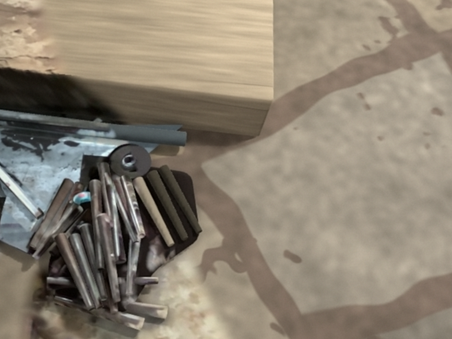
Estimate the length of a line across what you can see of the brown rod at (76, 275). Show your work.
Physical size ≈ 16.1 cm
Endpoints: (58, 234), (92, 309)
Apparent size = √((92 − 58)² + (309 − 234)²) = 82 px
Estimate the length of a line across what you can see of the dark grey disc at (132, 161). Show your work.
Physical size ≈ 9.0 cm
Endpoints: (109, 161), (151, 161)
Apparent size = 151 − 109 = 42 px
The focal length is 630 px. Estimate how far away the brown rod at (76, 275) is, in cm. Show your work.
Depth = focal length × physical size ÷ apparent size = 630 × 16.1 ÷ 82 = 123.7 cm
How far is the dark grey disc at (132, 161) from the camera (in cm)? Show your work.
Depth = focal length × physical size ÷ apparent size = 630 × 9.0 ÷ 42 = 135.0 cm
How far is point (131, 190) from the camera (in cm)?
127.5
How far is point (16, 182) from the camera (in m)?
1.29
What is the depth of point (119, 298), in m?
1.17
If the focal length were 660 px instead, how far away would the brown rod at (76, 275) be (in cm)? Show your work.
Depth = focal length × physical size ÷ apparent size = 660 × 16.1 ÷ 82 = 129.6 cm
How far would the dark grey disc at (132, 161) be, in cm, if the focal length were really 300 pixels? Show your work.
Depth = focal length × physical size ÷ apparent size = 300 × 9.0 ÷ 42 = 64.3 cm
